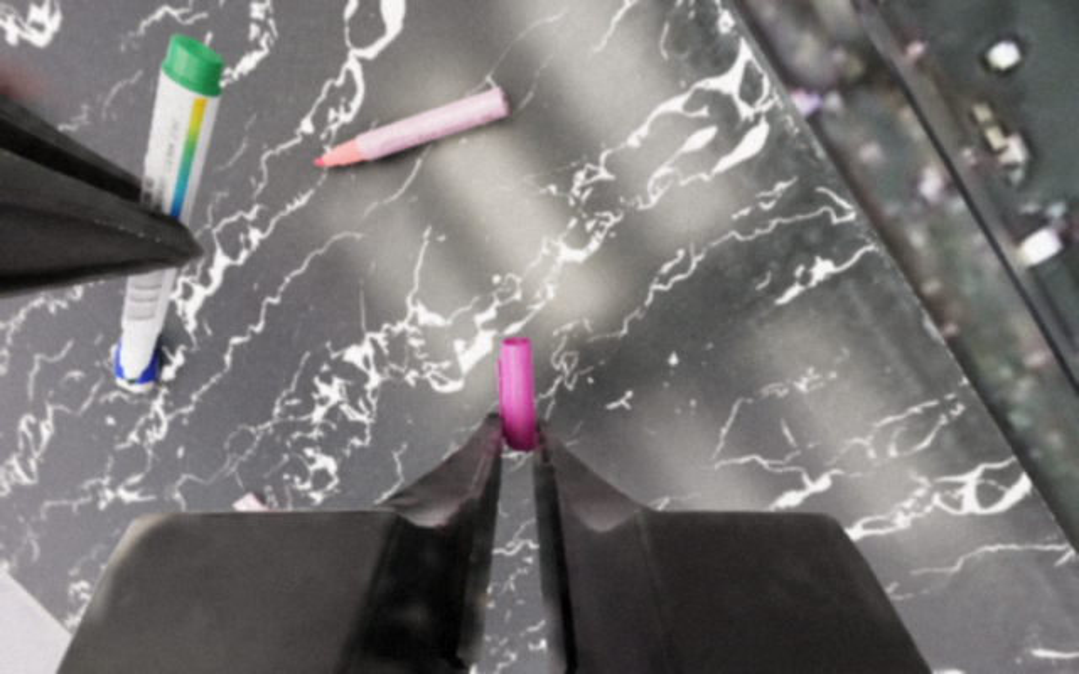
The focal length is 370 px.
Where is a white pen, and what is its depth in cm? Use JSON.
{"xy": [182, 73], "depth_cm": 8.5}
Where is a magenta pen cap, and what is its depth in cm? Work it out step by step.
Position in the image: (518, 369)
Edges: (512, 337), (519, 451)
Size in the image = √((519 − 512)² + (451 − 337)²) = 114 px
True size ≈ 4.2 cm
Distance from the camera = focal length × true size ÷ size in the image = 370 × 4.2 ÷ 114 = 13.6 cm
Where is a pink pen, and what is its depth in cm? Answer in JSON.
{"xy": [472, 112], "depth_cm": 16.3}
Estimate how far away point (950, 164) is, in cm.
14.9
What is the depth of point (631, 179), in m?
0.169
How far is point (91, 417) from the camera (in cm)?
27.3
